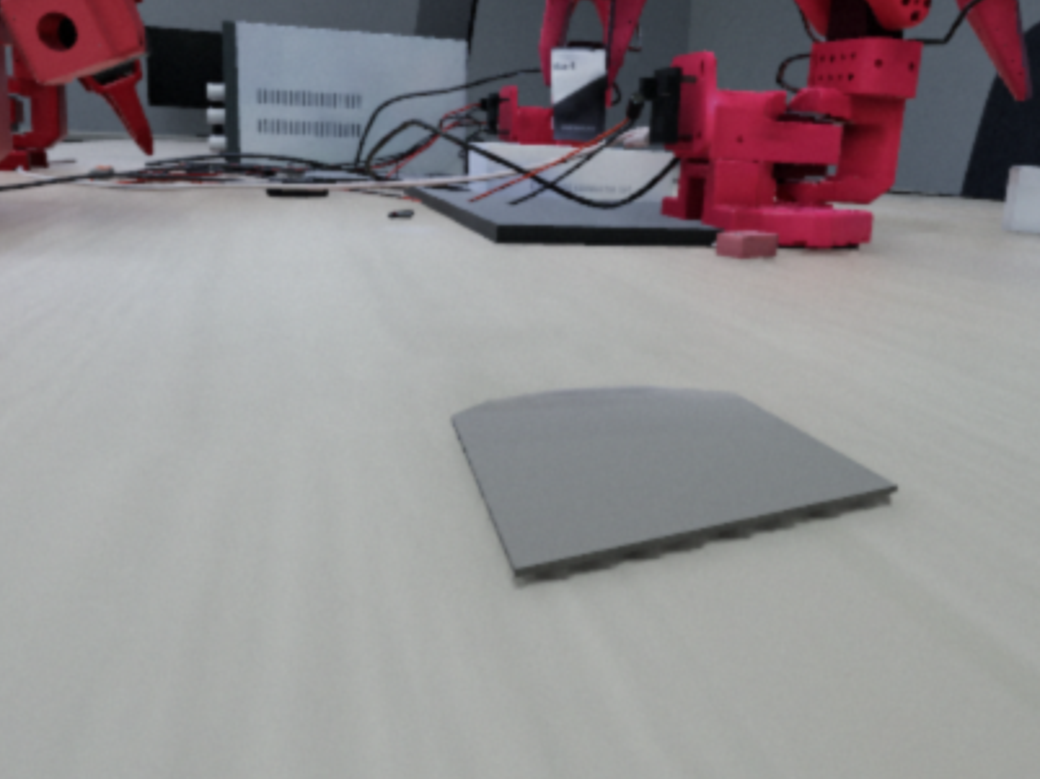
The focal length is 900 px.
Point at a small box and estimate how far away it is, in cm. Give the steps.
Position in the image: (585, 120)
Opposite edges: (579, 46), (579, 142)
Apparent span = 142 − 46 = 96 px
Real span ≈ 6.3 cm
Depth = focal length × real span ÷ apparent span = 900 × 6.3 ÷ 96 = 59.1 cm
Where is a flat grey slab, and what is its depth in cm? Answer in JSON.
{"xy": [606, 472], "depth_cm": 12.3}
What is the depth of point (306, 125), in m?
0.840
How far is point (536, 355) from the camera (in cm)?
19.7
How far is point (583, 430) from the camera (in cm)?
14.0
